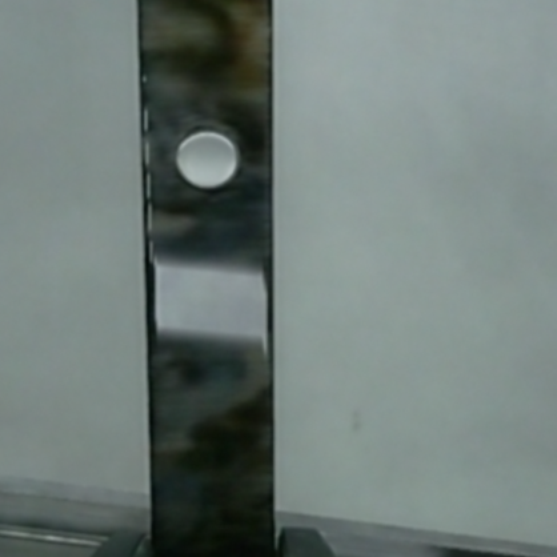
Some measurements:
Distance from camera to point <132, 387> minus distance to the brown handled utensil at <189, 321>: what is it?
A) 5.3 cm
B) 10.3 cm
B)
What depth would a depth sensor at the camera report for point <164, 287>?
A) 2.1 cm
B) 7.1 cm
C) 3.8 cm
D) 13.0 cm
D)
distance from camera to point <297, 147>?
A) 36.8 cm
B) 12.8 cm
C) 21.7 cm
C)
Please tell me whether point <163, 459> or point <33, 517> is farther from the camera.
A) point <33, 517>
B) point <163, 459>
A)
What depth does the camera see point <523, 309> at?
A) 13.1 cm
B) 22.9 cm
B)
